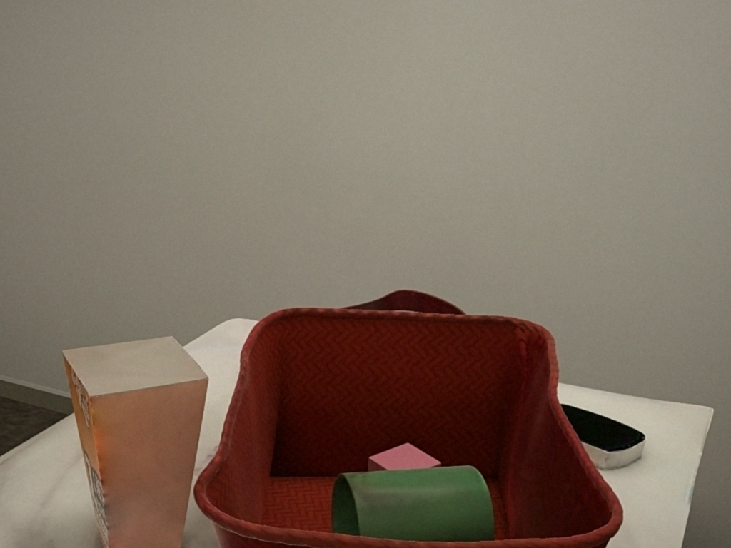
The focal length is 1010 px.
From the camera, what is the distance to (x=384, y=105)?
2025 millimetres

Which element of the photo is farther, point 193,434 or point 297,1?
point 297,1

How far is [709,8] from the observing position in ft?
5.673

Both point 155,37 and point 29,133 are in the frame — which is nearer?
point 155,37

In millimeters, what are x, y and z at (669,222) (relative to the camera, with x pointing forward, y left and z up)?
(1860, -560, 95)

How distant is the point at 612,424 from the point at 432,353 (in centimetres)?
24.5

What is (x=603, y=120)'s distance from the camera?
1.856 meters

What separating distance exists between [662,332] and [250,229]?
90.4cm

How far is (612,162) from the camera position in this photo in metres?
1.871

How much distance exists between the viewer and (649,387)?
196.7cm

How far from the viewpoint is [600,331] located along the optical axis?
1.975m

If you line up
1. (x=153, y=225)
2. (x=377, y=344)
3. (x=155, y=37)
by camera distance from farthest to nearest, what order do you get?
(x=153, y=225), (x=155, y=37), (x=377, y=344)

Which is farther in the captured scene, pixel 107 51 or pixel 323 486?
pixel 107 51

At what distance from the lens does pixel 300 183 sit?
215.4cm

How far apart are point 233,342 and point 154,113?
1.113 m

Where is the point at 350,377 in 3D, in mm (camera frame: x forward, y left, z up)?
(944, 14, -97)

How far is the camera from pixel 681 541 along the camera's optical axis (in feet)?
2.947

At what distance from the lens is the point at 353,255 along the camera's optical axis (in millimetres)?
2151

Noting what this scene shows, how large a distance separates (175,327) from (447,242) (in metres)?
0.739

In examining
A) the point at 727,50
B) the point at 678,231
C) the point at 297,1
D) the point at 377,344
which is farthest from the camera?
the point at 297,1

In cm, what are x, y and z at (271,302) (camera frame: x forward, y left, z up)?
(227.2, 21.1, -6.5)

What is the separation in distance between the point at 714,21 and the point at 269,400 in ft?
3.942

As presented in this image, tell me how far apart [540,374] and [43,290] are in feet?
6.338
